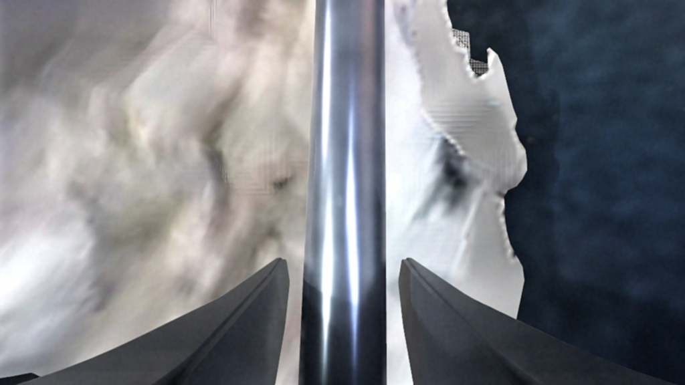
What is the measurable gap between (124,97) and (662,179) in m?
0.192

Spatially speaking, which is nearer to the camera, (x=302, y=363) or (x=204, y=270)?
(x=302, y=363)

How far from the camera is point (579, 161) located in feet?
0.519

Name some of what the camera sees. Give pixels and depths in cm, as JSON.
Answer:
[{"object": "long silver metal ladle", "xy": [356, 292], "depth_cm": 8.9}]

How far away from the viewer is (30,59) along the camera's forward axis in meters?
0.156

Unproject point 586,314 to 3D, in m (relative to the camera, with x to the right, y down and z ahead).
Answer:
(0.084, 0.042, 0.141)

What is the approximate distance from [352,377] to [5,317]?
0.125 m

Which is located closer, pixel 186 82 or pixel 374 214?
pixel 374 214

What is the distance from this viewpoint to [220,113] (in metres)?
0.153

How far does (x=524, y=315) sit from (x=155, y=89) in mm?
157

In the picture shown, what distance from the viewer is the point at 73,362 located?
0.449 ft

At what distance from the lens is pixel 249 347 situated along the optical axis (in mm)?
73

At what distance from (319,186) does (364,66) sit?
0.106 feet

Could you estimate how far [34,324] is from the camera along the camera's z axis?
5.44 inches

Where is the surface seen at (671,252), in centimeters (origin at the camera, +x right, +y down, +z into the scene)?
(10.8, 2.0, 13.6)

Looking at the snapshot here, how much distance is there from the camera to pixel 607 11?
0.516ft

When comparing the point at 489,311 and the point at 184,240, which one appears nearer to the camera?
the point at 489,311

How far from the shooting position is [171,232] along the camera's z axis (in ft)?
0.531
